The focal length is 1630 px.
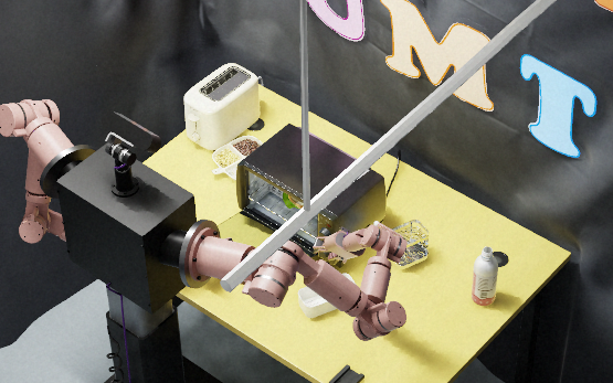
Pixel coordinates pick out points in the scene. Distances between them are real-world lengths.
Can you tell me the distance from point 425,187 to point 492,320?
53.8cm

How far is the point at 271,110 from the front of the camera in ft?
16.45

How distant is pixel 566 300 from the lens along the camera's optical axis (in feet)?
15.58

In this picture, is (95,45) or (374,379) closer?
(374,379)

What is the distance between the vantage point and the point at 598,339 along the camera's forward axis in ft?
15.45

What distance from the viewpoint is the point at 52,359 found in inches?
207.98

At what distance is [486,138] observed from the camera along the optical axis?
456.8 centimetres

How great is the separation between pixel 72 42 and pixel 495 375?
5.578ft

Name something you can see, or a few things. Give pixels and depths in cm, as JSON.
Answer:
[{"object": "cream toaster", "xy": [212, 113], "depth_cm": 477.4}, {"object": "white divided snack tray", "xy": [234, 150], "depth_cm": 486.7}, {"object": "black channel block", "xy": [340, 381], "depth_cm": 425.7}, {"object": "wire utensil basket", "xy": [408, 257], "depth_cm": 450.8}]

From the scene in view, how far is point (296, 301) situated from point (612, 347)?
95.2cm

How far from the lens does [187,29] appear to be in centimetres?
514.4

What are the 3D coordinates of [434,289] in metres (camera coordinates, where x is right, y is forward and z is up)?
(0.353, 4.484, -0.271)

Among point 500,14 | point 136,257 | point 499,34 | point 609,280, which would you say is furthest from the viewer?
point 609,280

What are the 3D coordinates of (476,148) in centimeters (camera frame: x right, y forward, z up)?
(48.3, 462.9, 12.2)

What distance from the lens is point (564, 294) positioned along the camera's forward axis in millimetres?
4735

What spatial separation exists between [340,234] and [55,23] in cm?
113.4

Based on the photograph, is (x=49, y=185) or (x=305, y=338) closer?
(x=49, y=185)

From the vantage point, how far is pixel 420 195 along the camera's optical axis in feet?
15.56
